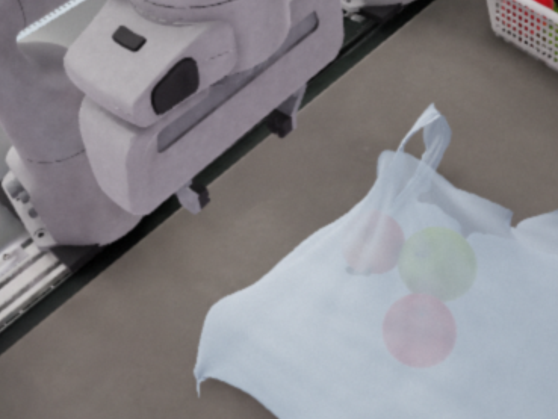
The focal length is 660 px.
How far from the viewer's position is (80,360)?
0.725 metres

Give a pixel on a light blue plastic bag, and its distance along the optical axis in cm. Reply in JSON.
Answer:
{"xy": [528, 319], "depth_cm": 59.8}

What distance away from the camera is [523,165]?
0.844 m

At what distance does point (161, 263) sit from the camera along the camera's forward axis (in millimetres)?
801

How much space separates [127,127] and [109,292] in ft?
1.548

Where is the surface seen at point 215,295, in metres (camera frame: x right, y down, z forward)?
(-0.075, 0.101, 0.764)

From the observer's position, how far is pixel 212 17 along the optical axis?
12.99 inches

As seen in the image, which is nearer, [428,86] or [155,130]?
[155,130]

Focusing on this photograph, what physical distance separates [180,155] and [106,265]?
469 millimetres

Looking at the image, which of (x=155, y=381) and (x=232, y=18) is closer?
(x=232, y=18)

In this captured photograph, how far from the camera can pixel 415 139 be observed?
2.922ft

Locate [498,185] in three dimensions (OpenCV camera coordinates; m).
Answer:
(0.269, -0.029, 0.828)

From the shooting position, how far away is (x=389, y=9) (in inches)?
41.30

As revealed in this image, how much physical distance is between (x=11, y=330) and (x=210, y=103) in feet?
1.694

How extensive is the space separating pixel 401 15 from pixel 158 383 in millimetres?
712

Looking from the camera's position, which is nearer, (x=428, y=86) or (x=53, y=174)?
(x=53, y=174)

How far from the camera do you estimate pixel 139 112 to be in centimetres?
32.8

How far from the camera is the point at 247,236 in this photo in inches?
32.07
